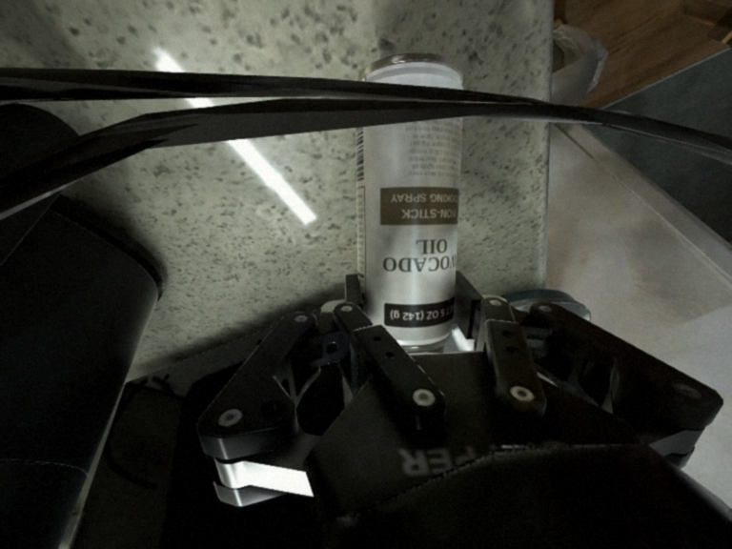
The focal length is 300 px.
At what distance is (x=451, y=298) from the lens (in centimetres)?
14.9

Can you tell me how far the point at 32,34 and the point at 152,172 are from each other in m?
0.076

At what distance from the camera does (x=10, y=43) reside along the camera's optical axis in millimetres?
143

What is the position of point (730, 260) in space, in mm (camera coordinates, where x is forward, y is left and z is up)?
(585, -714, 27)

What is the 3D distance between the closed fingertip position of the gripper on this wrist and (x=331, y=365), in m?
0.137

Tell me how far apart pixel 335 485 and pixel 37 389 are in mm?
190

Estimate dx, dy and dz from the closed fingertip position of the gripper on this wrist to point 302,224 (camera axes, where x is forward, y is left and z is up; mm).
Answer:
(81, 75, 50)

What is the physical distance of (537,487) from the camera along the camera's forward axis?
0.124 feet

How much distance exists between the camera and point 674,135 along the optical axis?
7.1cm

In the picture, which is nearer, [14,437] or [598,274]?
[14,437]

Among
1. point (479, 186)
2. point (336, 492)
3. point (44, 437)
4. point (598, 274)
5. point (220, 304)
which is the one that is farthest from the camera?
point (598, 274)

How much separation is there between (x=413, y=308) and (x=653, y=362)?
0.270ft

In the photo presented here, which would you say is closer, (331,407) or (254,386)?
(254,386)

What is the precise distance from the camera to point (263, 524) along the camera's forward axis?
0.752ft

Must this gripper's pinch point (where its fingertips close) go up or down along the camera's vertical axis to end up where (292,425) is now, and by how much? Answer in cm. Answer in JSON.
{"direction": "down", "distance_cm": 3.2}

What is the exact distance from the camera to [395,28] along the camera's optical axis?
0.523ft

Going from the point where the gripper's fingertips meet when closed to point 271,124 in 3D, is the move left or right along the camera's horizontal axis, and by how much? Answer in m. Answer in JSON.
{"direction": "left", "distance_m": 0.035}

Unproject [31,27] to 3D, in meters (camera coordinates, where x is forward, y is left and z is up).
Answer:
(0.140, 0.156, 0.115)

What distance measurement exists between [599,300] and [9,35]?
2.868 ft

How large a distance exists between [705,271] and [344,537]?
2.904 feet

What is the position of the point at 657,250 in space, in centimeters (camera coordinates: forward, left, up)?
(66.0, -64.3, 5.4)

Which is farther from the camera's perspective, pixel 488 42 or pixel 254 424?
pixel 488 42

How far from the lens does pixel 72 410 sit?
0.557 feet

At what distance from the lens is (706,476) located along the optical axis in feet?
1.542

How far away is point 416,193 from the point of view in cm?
12.9

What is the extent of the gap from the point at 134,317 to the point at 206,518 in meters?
0.179

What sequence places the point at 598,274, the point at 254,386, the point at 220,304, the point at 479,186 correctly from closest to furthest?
the point at 254,386 → the point at 479,186 → the point at 220,304 → the point at 598,274
